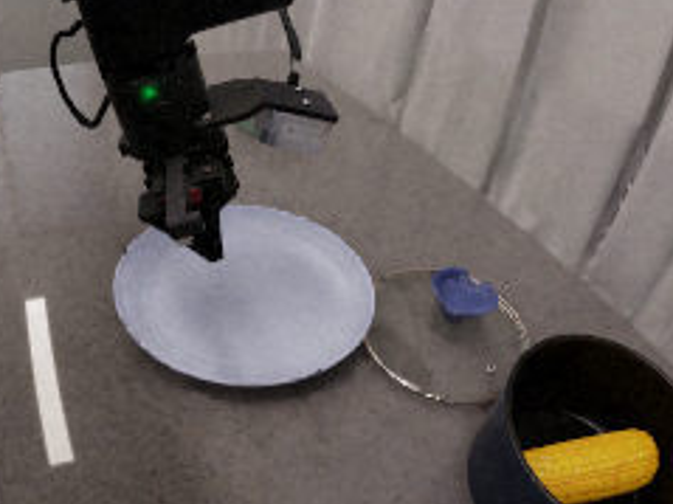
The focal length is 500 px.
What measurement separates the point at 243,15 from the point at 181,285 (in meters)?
0.260

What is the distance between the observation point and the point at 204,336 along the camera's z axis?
0.394 meters

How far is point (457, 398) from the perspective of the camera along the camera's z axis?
39.0cm

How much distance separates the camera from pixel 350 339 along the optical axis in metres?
0.406

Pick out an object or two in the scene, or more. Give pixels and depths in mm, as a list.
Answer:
- light blue plate [206, 313]: 413 mm
- dark blue pot [513, 502]: 274 mm

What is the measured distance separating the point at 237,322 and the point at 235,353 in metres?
0.034

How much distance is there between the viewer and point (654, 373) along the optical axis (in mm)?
335

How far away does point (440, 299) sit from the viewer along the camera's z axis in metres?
0.413

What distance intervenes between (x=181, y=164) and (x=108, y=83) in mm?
62

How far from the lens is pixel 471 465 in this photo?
33.1cm

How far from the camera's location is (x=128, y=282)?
408mm

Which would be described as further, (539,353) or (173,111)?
(539,353)

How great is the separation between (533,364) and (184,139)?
28.9cm

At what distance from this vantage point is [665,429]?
322 millimetres

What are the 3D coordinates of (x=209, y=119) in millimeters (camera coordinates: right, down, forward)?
(-70, -73, 265)

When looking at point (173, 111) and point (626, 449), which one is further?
point (626, 449)

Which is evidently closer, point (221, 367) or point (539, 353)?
point (539, 353)

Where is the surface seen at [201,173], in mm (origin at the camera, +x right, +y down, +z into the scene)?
(-76, -44, 272)
